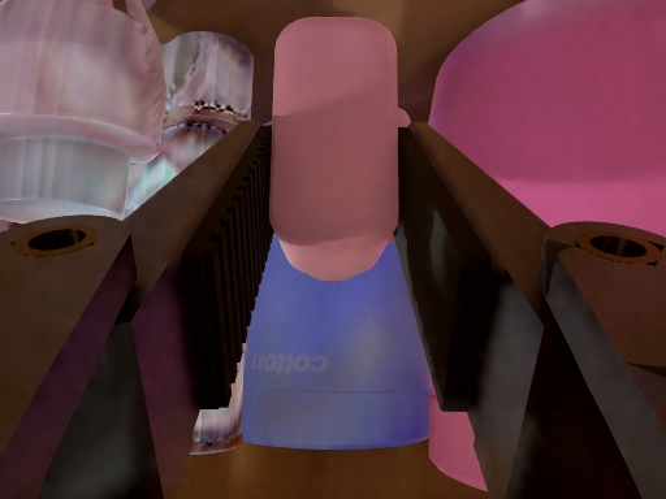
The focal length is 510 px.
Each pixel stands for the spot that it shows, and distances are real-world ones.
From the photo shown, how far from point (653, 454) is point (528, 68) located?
0.12 metres

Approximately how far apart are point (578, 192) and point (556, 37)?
40 millimetres

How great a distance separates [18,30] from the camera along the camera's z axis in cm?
9.6

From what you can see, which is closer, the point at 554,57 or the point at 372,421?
the point at 554,57

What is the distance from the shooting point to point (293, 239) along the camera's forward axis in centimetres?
9.5

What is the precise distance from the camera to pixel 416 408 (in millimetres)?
186

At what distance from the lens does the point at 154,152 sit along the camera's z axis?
112 mm

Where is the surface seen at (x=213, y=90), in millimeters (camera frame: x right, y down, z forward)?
(-34, -45, 143)

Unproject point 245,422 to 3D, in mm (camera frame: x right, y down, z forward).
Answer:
(-31, 61, 179)

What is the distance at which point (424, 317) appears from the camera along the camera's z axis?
0.07 m

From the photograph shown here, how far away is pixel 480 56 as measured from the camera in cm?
13.7

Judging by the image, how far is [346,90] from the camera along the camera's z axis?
0.314 ft

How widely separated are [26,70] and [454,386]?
9.3 centimetres

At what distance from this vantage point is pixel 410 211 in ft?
0.27

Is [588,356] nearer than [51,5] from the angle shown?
Yes

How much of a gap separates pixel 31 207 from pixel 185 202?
5.6 cm

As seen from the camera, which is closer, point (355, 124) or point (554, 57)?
point (355, 124)
